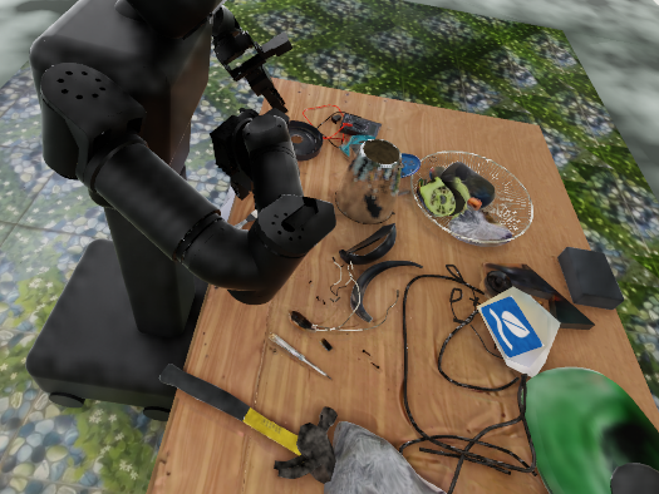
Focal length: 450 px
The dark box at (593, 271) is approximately 11.6cm in width.
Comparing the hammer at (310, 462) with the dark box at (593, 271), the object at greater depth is the dark box.
